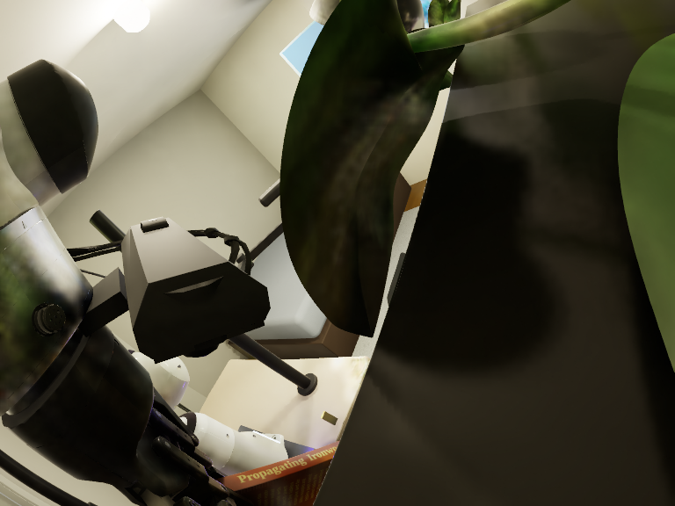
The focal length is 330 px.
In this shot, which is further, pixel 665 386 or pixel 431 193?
pixel 431 193

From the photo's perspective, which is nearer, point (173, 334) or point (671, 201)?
point (671, 201)

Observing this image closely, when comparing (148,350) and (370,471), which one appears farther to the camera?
(148,350)

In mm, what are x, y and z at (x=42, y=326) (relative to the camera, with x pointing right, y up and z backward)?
(-93, -23, -71)

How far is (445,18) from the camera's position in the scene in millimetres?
439

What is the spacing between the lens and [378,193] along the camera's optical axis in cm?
11.0

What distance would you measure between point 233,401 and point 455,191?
1114 mm

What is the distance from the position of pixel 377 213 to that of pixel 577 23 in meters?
0.131

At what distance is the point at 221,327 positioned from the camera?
0.303 feet

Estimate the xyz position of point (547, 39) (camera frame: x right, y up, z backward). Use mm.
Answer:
(91, 93, -99)

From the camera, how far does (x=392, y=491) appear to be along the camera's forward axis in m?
0.034

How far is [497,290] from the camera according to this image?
0.151ft

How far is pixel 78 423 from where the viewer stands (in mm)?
84

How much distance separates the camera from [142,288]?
8.5cm

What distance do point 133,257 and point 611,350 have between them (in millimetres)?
150

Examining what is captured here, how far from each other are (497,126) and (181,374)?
0.587 m

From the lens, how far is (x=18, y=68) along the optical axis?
636 mm
